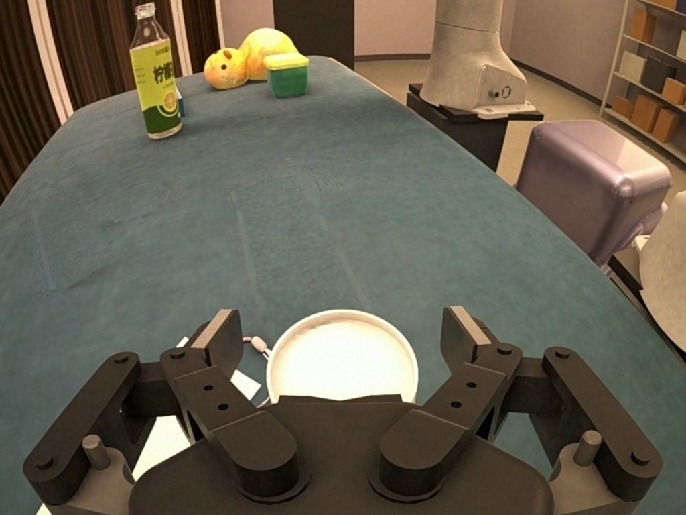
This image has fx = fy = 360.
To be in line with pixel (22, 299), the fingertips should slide 0.320m to the left.
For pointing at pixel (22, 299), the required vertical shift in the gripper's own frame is down.
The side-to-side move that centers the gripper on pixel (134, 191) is 0.255m to the left.
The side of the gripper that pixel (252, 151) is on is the left.
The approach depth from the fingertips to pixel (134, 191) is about 0.250m.
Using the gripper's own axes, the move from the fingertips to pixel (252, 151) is 0.115m to the left, 0.091m up and 0.318m forward.
